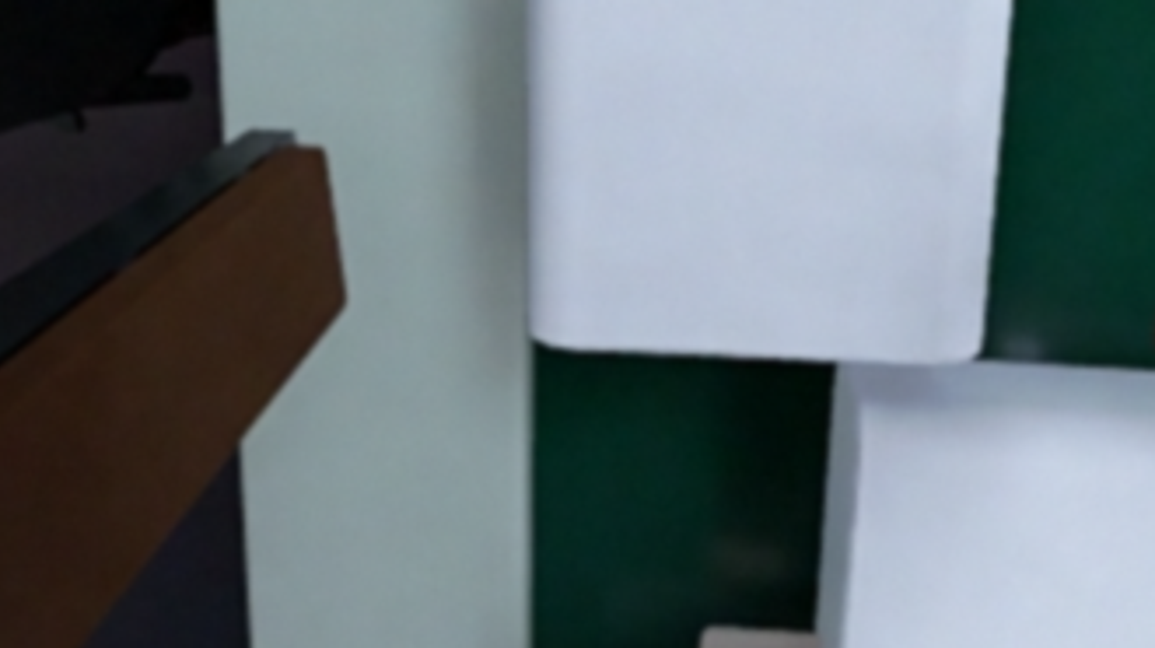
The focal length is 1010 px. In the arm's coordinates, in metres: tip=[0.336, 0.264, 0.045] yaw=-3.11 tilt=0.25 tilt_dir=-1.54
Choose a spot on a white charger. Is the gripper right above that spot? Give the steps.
White charger: pixel (834, 43)
Spot straight below the gripper: (748, 208)
Error right in the picture ≈ 0.008 m
Error up in the picture ≈ 0.018 m
Picture right, in the arm's axes = (cos(yaw), sin(yaw)) = (cos(-3.11), sin(-3.11)) = (-1.000, -0.032)
Picture up, in the arm's axes = (-sin(yaw), cos(yaw)) = (0.032, -1.000)
Move = error right × picture right + error up × picture up = 0.008 × (-1.000, -0.032) + 0.018 × (0.032, -1.000) = (-0.007, -0.018) m
New position = tip + move = (0.336, 0.264) + (-0.007, -0.018) = (0.329, 0.246) m
Length of the move = √((-0.007)² + (-0.018)²) = 0.019 m
Lined up (within 0.02 m)? 0.019 < 0.02, so yes
